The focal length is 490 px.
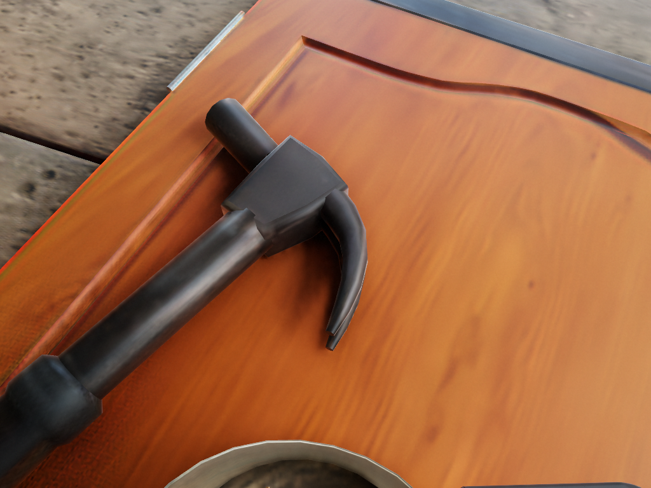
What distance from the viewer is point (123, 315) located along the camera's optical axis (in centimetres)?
19.8

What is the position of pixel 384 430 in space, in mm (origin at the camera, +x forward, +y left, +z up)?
(204, -24, -77)

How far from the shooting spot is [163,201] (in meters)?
0.26

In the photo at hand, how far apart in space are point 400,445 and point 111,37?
32.6cm

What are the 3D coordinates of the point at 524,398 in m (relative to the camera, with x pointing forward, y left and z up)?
(0.209, -0.084, -0.065)

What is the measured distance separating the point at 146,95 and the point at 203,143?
0.245ft

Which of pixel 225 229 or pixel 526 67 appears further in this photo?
pixel 526 67

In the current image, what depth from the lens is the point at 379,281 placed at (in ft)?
0.78

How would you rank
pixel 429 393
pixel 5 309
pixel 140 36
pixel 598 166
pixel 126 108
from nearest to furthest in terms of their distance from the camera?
pixel 429 393 → pixel 5 309 → pixel 598 166 → pixel 126 108 → pixel 140 36

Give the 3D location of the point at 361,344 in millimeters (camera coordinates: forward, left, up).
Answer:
(222, -16, -45)

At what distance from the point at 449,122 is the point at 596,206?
0.09 meters

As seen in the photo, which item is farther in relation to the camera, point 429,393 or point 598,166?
point 598,166

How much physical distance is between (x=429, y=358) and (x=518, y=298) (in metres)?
0.05

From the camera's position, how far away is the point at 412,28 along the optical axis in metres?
0.32

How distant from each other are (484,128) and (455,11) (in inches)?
4.03

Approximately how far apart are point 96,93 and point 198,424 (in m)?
0.23

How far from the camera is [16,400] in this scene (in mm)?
176

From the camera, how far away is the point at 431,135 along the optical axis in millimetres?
280

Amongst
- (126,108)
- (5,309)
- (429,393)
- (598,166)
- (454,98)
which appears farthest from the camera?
(126,108)

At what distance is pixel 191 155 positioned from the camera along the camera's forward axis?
275 millimetres

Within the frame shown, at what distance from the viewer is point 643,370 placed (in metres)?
0.21

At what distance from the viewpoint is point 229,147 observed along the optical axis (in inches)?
10.09

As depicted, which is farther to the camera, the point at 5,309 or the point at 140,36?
the point at 140,36
